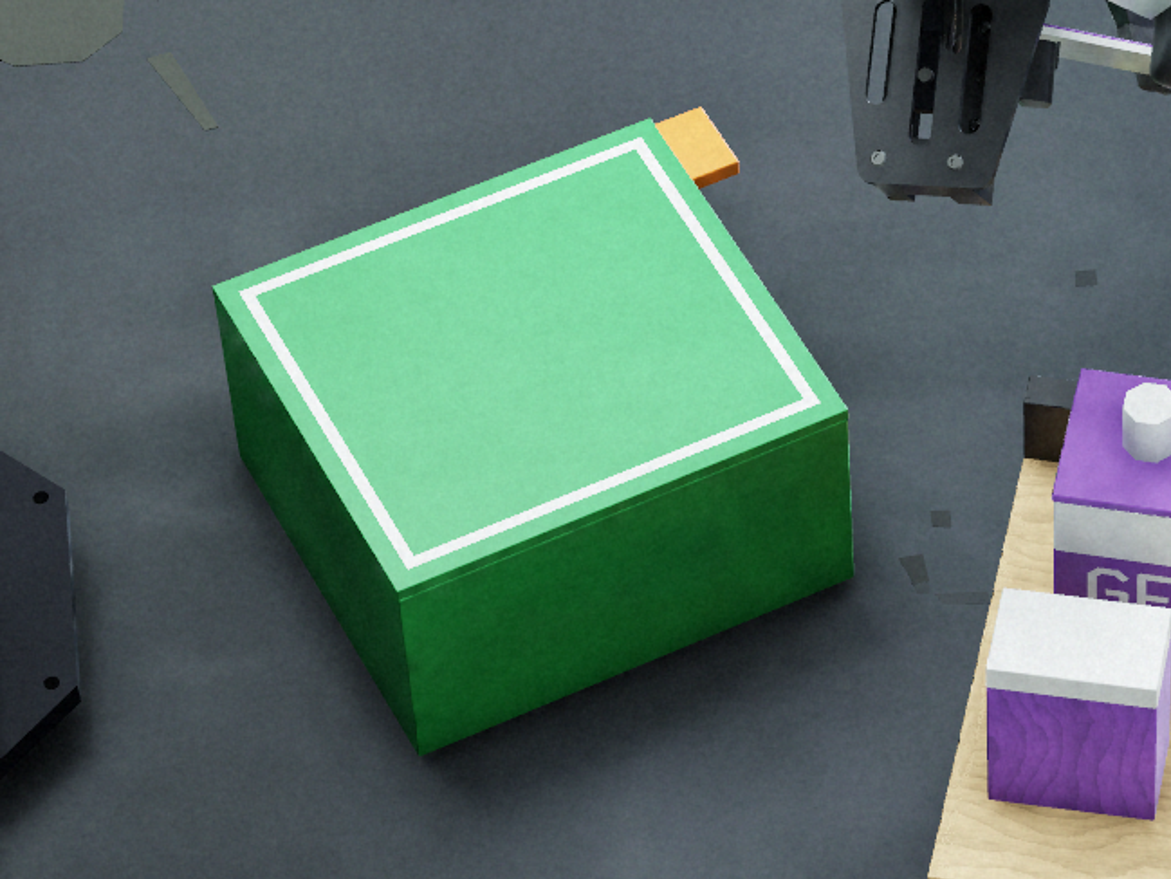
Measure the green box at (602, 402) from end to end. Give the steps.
Real size ≈ 19.0 cm
Opposite edges: (285, 534), (791, 324)
Size in pixels = √((791 − 285)² + (534 − 324)²) = 548 px
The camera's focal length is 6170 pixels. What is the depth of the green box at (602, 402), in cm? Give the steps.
Distance from the camera = focal length × real size ÷ size in pixels = 6170 × 19.0 ÷ 548 = 213.9 cm
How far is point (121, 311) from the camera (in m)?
2.19
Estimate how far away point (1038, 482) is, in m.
1.98
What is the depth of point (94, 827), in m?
2.05
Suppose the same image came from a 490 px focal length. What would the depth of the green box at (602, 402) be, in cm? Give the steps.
Distance from the camera = focal length × real size ÷ size in pixels = 490 × 19.0 ÷ 548 = 17.0 cm
